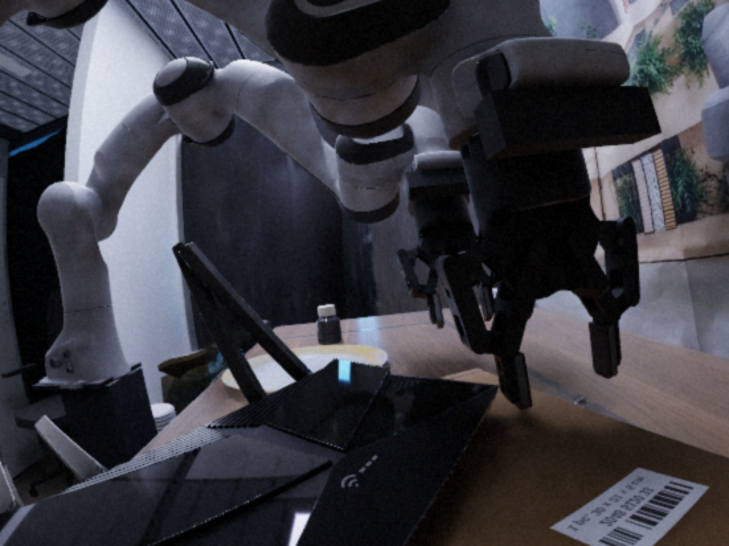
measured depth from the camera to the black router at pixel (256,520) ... 10.7cm
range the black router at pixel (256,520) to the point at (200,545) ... 2.1cm
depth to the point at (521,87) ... 14.3cm
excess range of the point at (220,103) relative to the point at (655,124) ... 50.6cm
